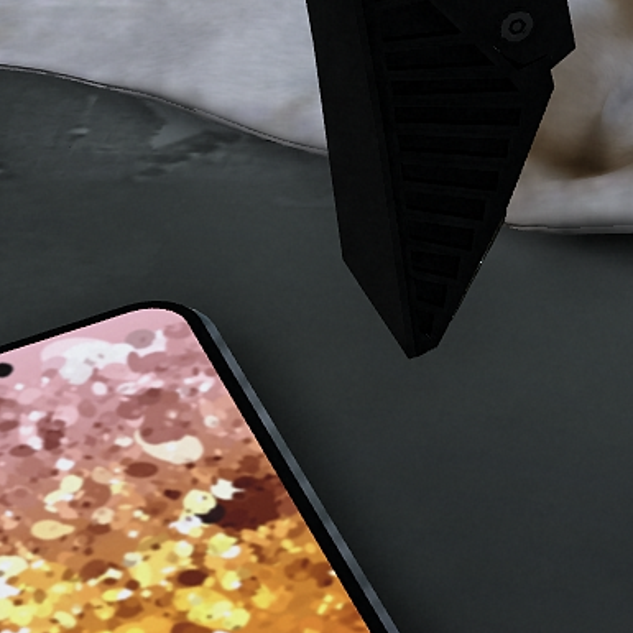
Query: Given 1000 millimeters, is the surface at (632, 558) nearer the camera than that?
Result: yes
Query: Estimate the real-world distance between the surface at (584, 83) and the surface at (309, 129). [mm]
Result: 47 millimeters
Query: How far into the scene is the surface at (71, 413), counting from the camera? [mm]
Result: 591 millimeters
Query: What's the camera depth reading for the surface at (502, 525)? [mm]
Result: 573 millimeters
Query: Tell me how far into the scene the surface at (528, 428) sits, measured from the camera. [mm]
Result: 591 millimeters
